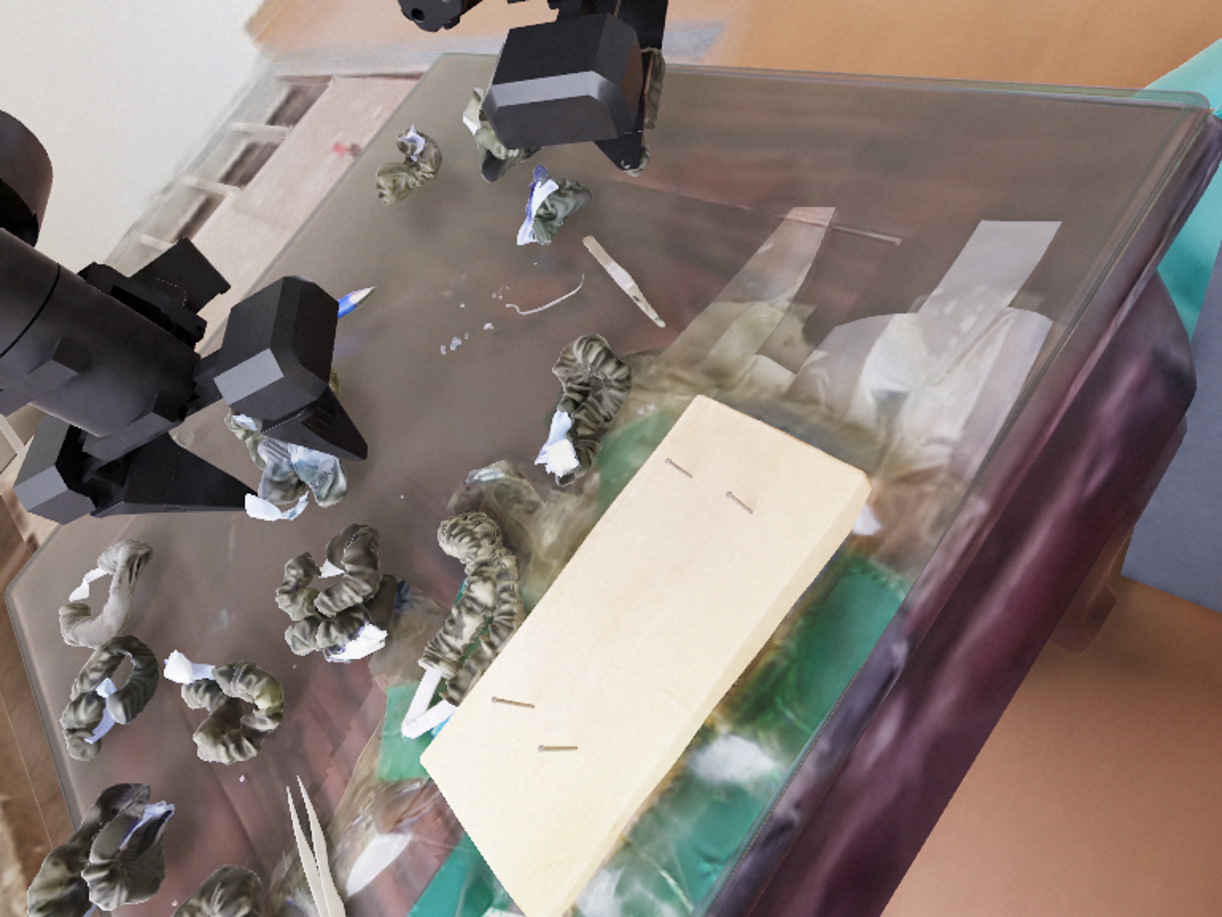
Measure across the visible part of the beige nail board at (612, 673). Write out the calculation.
Physical size ≈ 18.6 cm
Opposite edges: (480, 851), (790, 436)
Size in the image = √((790 - 480)² + (851 - 436)²) = 518 px
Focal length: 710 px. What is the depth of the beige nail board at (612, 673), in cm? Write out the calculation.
Distance = focal length × physical size / size in the image = 710 × 18.6 / 518 = 25.5 cm
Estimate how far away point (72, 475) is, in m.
0.347
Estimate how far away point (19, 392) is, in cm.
29.0
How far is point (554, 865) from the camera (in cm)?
23.7
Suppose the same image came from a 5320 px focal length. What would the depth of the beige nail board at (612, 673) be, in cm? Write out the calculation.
Distance = focal length × physical size / size in the image = 5320 × 18.6 / 518 = 191.0 cm
